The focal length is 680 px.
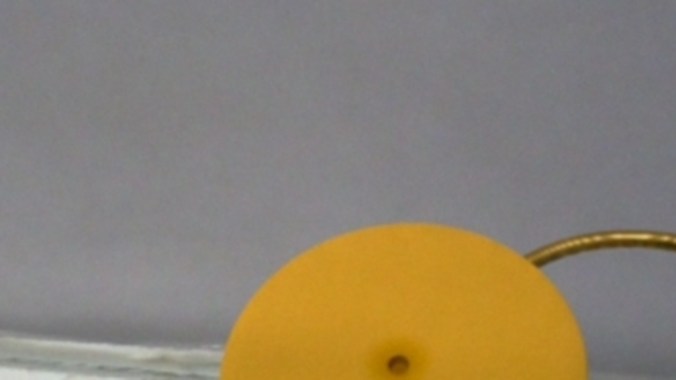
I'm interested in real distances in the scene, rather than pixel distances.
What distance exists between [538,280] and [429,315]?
25mm

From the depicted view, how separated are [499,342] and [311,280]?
0.150ft

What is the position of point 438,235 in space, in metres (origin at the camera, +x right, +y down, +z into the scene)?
(0.024, 0.012, 0.163)

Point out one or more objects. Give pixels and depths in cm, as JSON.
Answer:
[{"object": "yellow wine glass", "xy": [474, 346], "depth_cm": 14.2}]

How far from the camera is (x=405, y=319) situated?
0.150m

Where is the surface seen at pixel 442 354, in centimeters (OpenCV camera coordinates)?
(2.2, 3.5, 14.2)

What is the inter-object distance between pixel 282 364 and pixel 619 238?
0.279 ft

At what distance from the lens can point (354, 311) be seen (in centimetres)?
15.4

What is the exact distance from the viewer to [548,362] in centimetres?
13.4

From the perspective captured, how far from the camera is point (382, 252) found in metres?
0.163

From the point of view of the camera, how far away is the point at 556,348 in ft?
0.444

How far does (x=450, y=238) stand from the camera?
0.162m

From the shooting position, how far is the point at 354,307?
15.4 cm

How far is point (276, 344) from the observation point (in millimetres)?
149
